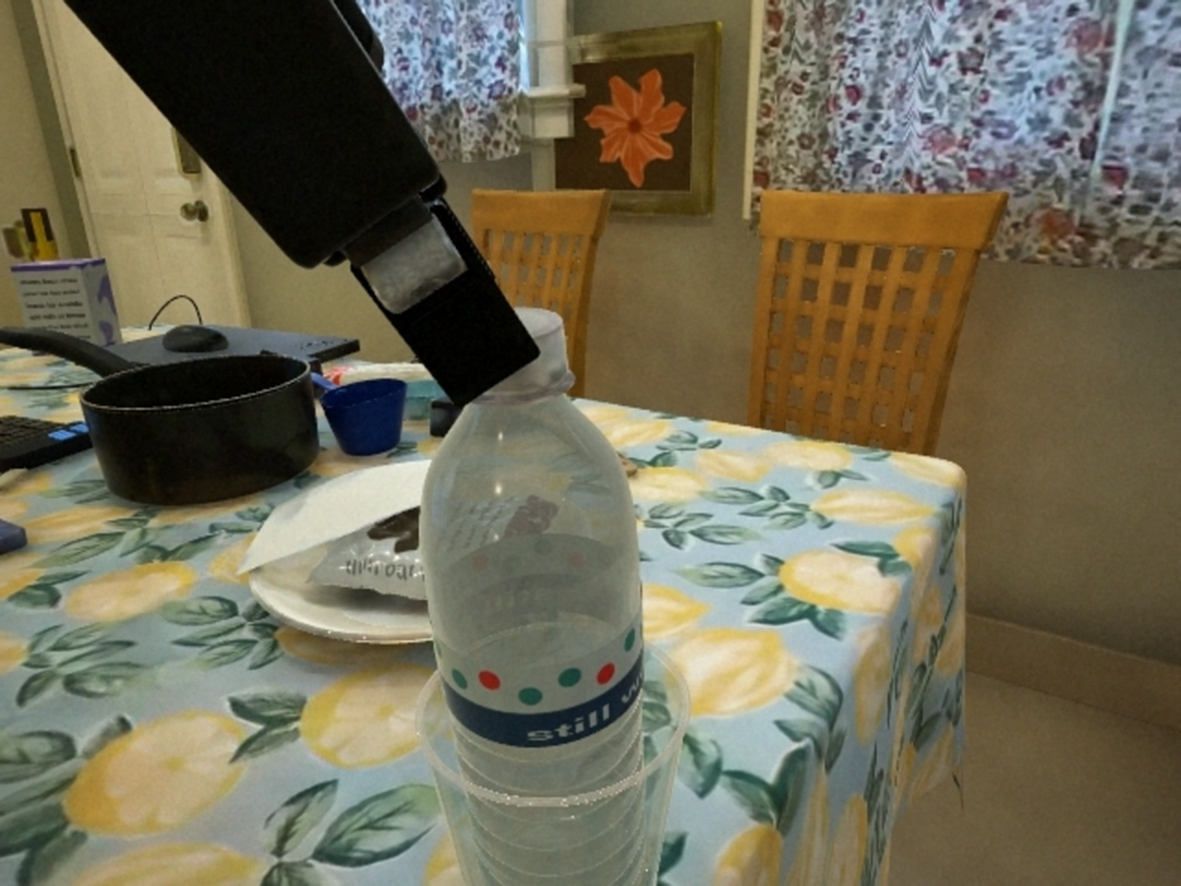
What is the width of the chair located at (901, 222) (m)?
=> 0.368
From the camera, how far is the clear water bottle located at (489, 499) (m)?
=> 0.198
At what distance from the camera does the mouse located at (183, 333) appear (m)?
=> 1.096
The white paper located at (401, 488) — depth (m)?
=> 0.512
